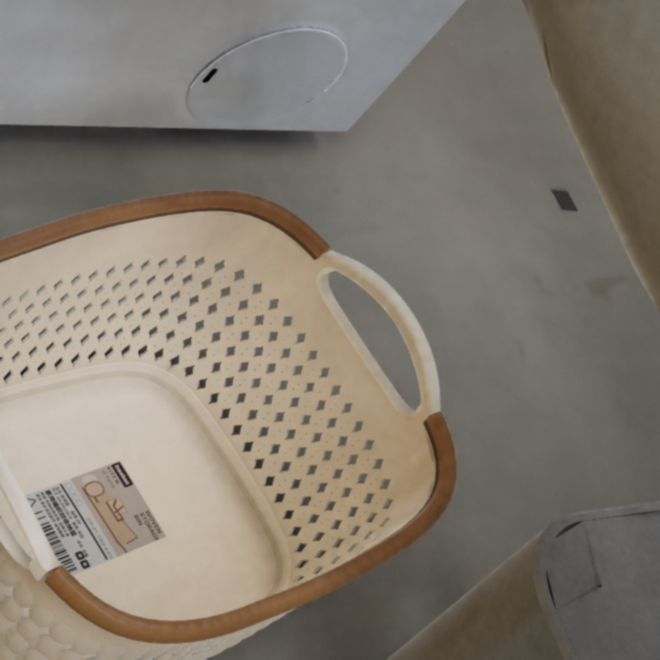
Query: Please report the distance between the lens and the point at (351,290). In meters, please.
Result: About 1.47 metres
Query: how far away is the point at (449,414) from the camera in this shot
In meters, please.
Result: About 1.45 metres
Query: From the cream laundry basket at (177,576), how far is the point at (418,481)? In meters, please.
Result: About 0.15 metres
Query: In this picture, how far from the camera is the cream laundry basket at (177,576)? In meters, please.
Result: About 1.25 metres
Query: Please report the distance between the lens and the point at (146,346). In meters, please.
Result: About 1.31 metres
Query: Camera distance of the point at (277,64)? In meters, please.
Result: About 1.39 metres
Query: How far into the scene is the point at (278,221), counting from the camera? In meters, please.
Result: About 1.24 metres
